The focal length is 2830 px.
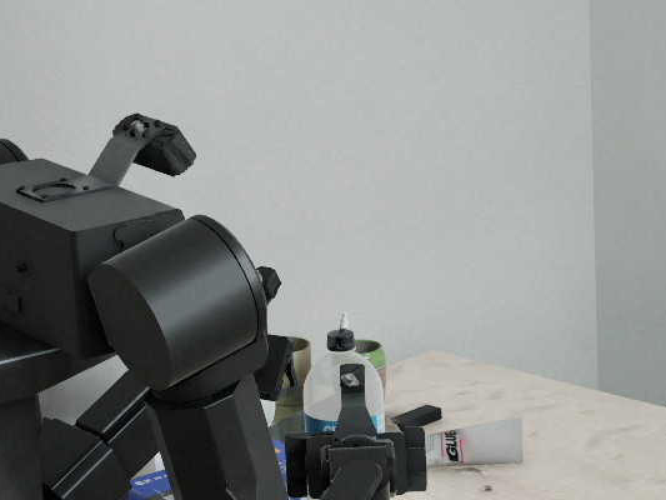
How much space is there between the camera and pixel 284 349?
3079 millimetres

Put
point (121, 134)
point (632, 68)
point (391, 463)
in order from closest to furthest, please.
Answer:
point (121, 134) → point (391, 463) → point (632, 68)

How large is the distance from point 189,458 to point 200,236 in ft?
0.643

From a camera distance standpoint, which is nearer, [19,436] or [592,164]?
[19,436]

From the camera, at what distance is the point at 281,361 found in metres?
3.075

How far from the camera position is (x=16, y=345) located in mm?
2510

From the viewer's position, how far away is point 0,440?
2.505 m

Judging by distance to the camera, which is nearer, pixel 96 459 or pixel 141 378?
pixel 141 378

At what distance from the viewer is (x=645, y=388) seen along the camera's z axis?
3915 mm

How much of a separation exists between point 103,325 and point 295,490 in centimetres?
56.3

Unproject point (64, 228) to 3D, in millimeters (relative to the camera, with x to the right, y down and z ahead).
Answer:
(-232, -19, 2442)

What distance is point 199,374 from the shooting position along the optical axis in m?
2.407

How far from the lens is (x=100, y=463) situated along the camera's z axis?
289.0 cm

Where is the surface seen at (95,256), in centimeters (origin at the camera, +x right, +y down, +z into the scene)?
(-20.6, 0.6, 244.7)

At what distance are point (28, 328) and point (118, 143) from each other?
194 millimetres

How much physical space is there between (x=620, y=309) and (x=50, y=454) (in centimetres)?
123.1

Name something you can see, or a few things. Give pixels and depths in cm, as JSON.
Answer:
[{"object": "grey glue tube", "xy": [491, 439], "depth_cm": 326.0}]

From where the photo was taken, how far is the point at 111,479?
2.907m
